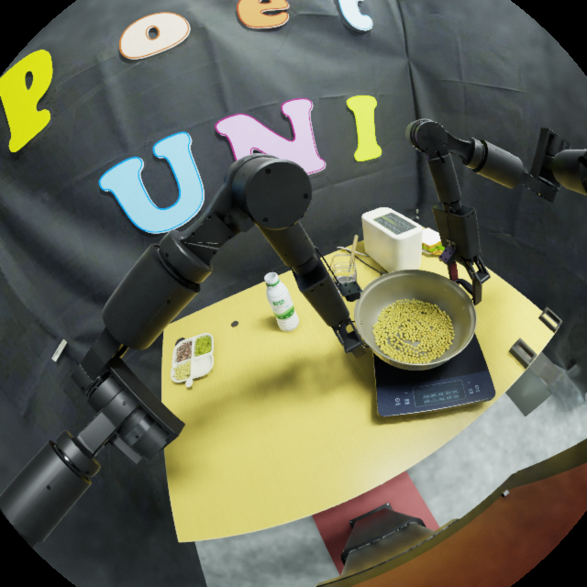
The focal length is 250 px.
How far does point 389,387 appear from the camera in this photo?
1.577 ft

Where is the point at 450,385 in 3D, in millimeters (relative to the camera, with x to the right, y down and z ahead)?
(333, 195, 436)

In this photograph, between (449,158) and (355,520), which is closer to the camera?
(449,158)

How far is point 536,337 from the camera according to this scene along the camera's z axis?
0.464 metres

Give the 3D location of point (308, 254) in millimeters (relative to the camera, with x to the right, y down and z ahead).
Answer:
(19, -50, 317)

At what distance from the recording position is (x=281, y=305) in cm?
66.3

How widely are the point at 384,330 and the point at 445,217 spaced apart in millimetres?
284

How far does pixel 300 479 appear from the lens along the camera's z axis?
1.384 feet

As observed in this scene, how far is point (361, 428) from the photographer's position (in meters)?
0.475

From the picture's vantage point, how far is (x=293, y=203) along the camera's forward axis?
7.78 inches

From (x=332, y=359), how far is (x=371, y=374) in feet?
0.357

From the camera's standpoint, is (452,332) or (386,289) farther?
(386,289)

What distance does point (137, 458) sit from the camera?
0.227 metres

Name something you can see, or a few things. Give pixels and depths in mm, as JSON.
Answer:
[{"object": "white divided plate", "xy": [204, 367], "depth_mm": 704}, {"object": "white milk drink bottle", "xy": [279, 294], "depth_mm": 645}, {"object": "white toaster", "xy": [385, 229], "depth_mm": 726}, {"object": "metal pot", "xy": [457, 301], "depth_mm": 497}]

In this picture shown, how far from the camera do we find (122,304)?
0.206m

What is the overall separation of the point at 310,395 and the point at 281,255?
1.281 feet

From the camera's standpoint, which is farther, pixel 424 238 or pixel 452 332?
pixel 424 238

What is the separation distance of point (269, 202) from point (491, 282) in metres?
0.820
